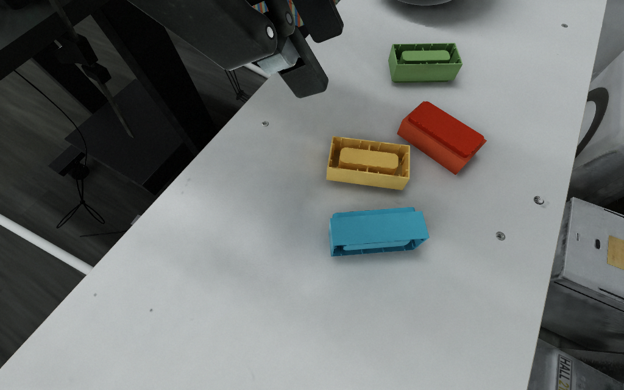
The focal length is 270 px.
### Quick one: the red toy block seen at (425, 131) nearer the lens than the blue toy block seen at (355, 232)? (Y/N)
N

### Report the depth value at the green toy block seen at (415, 67).
262 millimetres

### How long would a straight line from the green toy block seen at (415, 67) to the yellow toy brick seen at (357, 168) be?
128 millimetres

### Which lies at the greater depth: the point at (190, 100) or the yellow toy brick seen at (357, 168)?
the point at (190, 100)

### Any idea how far the blue toy block seen at (355, 232) is from the red toy block seen at (425, 131)?
115 millimetres

